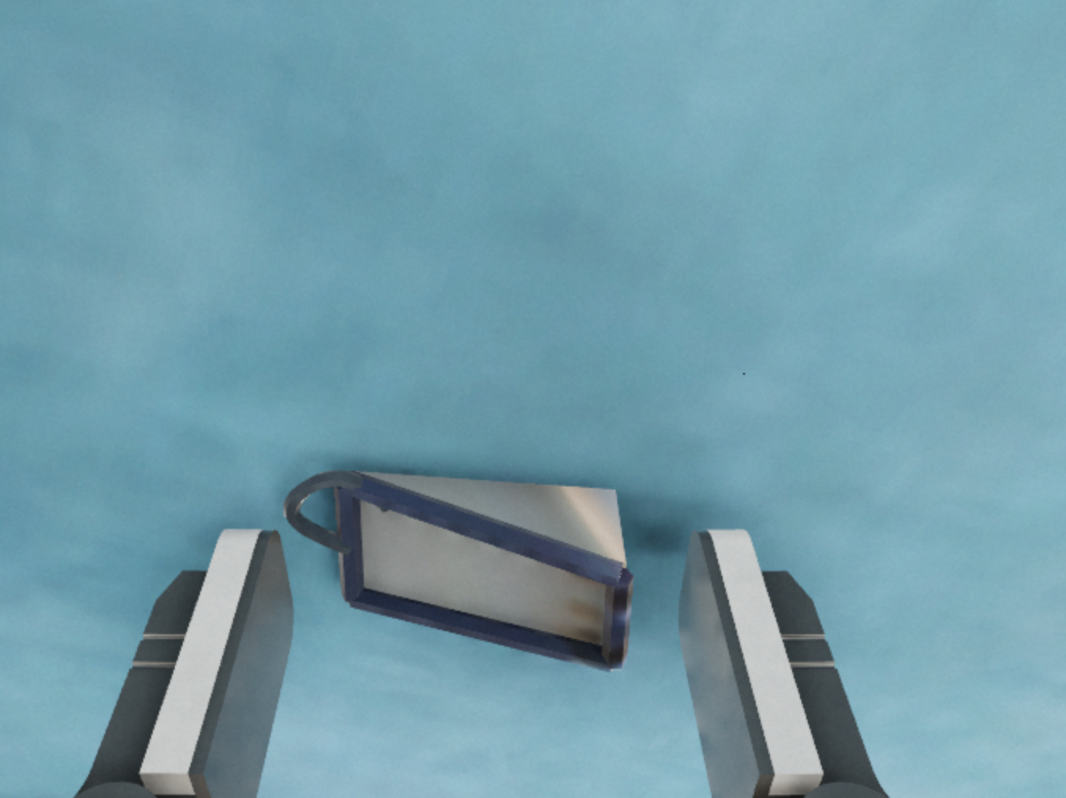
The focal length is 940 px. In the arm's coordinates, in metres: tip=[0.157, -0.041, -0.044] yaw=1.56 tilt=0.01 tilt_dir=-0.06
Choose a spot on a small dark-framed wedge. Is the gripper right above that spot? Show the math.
Small dark-framed wedge: at (436, 575)
Where the gripper would land: (485, 567)
Gap right in the image ≈ -0.008 m
Gap up in the image ≈ -0.004 m
Image right, in the arm's axes = (cos(yaw), sin(yaw)) = (cos(1.56), sin(1.56)) = (0.011, 1.000)
Image up, in the arm's axes = (-sin(yaw), cos(yaw)) = (-1.000, 0.011)
Move = gap right × image right + gap up × image up = -0.008 × (0.011, 1.000) + (-0.004) × (-1.000, 0.011) = (0.004, -0.008) m
Target = tip + move = (0.157, -0.041) + (0.004, -0.008) = (0.161, -0.049) m
Distance to move = √(0.004² + (-0.008)²) = 0.009 m
Lined up (within 0.02 m)? 0.009 < 0.02, so yes
